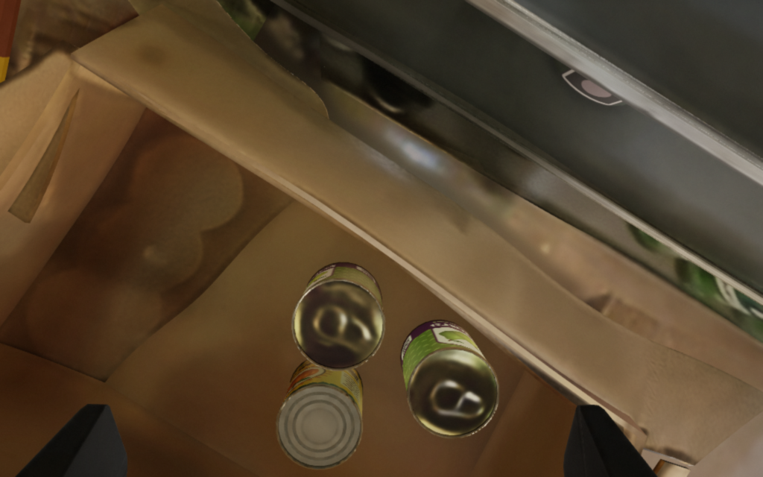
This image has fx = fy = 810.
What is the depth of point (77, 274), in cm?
55.9
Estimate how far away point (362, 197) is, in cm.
42.0
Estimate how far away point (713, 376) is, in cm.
47.4
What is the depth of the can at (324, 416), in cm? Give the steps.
True size ≈ 5.3 cm
Endpoints: (279, 408), (362, 424)
Apparent size = √((362 - 279)² + (424 - 408)²) = 85 px
Distance = focal length × true size / apparent size = 810 × 5.3 / 85 = 50.5 cm
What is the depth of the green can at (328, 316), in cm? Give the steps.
True size ≈ 5.6 cm
Endpoints: (292, 316), (384, 316)
Apparent size = 384 - 292 = 92 px
Distance = focal length × true size / apparent size = 810 × 5.6 / 92 = 49.3 cm
